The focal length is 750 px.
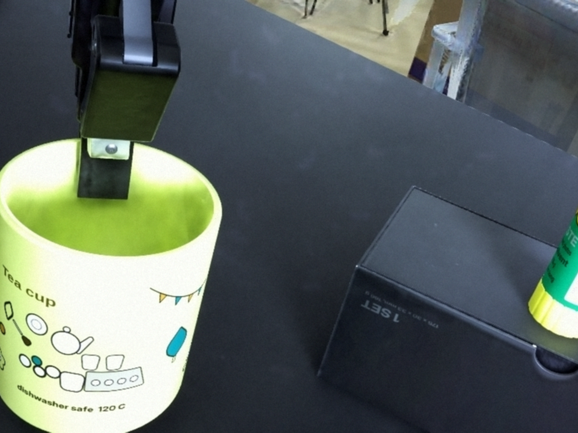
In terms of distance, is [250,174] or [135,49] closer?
[135,49]

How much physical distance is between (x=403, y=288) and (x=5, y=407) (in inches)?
7.37

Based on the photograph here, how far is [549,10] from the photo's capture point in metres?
1.05

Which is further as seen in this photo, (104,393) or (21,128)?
(21,128)

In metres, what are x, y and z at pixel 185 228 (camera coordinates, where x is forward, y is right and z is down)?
(0.333, -0.046, 0.005)

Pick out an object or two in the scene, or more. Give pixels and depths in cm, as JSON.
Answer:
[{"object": "black box", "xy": [400, 374], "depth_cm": 37.4}, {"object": "yellow-green cup", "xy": [73, 351], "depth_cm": 28.4}]

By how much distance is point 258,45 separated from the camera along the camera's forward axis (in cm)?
77.6

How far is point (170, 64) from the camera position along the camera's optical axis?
245 mm

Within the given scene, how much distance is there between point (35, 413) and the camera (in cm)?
30.7

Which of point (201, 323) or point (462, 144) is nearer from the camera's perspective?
point (201, 323)

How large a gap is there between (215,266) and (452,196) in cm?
23.3

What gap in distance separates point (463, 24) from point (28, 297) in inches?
41.60

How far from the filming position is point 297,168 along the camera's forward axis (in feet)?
1.90

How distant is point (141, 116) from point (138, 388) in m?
0.11

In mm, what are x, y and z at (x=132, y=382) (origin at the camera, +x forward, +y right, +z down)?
(301, -62, 66)

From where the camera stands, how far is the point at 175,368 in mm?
321

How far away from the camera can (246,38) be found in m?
0.78

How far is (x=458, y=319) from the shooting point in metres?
0.35
